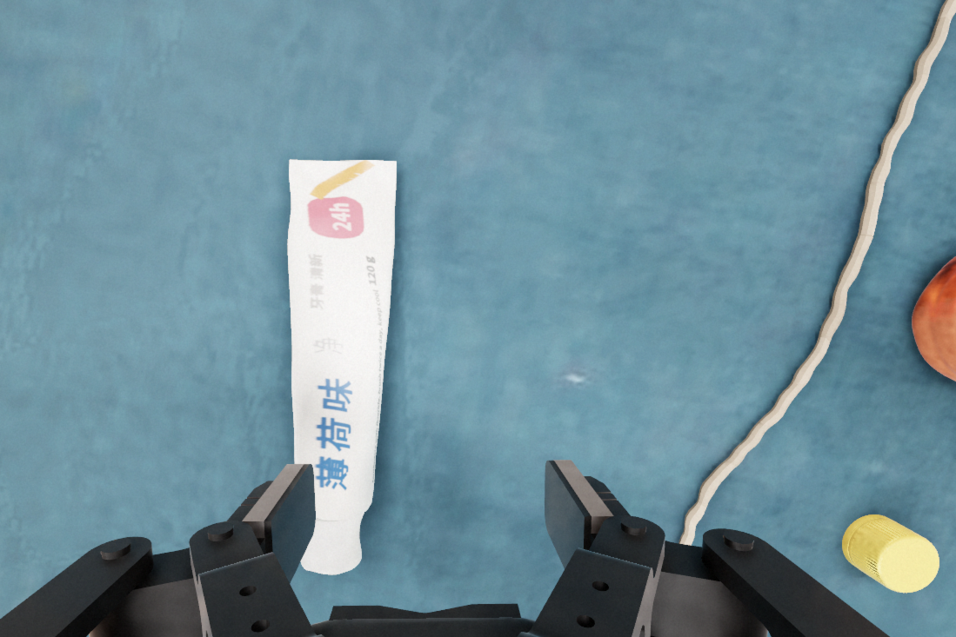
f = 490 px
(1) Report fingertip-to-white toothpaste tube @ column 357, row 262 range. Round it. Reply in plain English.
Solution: Approximately 11 cm.
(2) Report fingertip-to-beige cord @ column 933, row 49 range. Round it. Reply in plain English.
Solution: Approximately 29 cm.
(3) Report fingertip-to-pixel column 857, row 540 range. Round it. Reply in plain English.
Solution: Approximately 23 cm.
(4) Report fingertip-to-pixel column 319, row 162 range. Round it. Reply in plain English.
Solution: Approximately 16 cm.
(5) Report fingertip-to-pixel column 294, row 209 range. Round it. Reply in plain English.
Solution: Approximately 14 cm.
